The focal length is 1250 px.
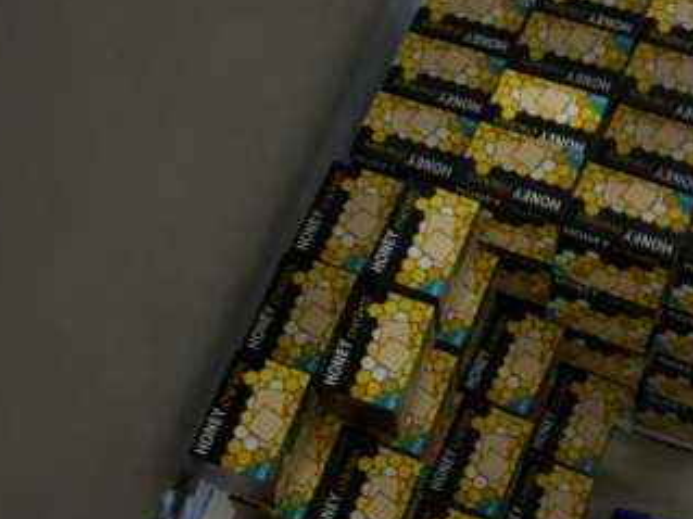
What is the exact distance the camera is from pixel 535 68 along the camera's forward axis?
1.664m

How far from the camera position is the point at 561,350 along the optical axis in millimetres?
1826

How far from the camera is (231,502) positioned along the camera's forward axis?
1573 mm

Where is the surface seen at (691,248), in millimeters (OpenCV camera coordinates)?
(419, -13, 1522)

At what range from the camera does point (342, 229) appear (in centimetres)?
158.0

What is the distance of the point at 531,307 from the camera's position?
5.832ft

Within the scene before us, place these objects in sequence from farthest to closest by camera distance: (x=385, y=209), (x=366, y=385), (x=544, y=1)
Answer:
(x=544, y=1)
(x=385, y=209)
(x=366, y=385)

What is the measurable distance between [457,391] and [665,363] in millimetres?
293

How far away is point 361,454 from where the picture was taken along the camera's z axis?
1569 millimetres

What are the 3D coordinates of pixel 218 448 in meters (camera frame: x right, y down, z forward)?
(-0.150, 0.222, 1.456)

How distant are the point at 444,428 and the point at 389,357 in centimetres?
25.8

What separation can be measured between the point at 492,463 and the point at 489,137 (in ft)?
1.434

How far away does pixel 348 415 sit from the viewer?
61.18 inches

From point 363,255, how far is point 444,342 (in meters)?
0.170

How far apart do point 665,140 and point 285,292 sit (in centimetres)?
52.3

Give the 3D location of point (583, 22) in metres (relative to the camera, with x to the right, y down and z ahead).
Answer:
(0.320, -0.320, 1.692)

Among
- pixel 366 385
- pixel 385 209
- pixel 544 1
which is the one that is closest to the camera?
pixel 366 385

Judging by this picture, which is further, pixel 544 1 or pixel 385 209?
pixel 544 1

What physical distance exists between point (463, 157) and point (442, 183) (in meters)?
0.043

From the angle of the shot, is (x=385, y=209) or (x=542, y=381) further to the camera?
(x=542, y=381)

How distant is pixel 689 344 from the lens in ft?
5.494

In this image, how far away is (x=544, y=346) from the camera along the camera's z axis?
5.725 feet

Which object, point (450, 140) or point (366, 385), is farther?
point (450, 140)
